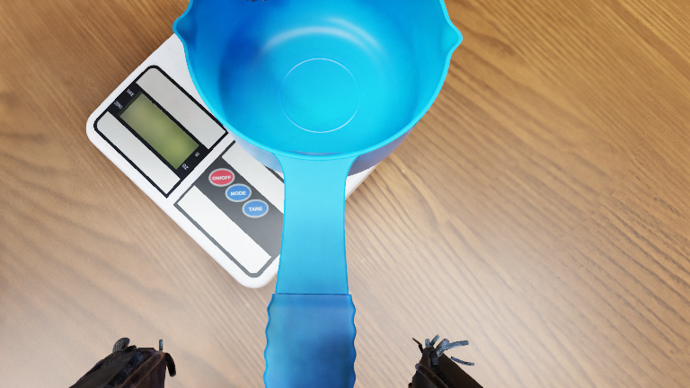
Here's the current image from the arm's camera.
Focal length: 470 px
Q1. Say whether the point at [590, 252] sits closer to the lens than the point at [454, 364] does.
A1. no

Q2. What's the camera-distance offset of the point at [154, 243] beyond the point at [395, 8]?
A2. 0.109 m

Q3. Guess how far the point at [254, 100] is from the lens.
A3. 0.195 m

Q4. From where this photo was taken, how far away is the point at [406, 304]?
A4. 0.294 m

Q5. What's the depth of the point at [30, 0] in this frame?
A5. 0.326 m

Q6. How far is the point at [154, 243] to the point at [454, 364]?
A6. 0.250 m

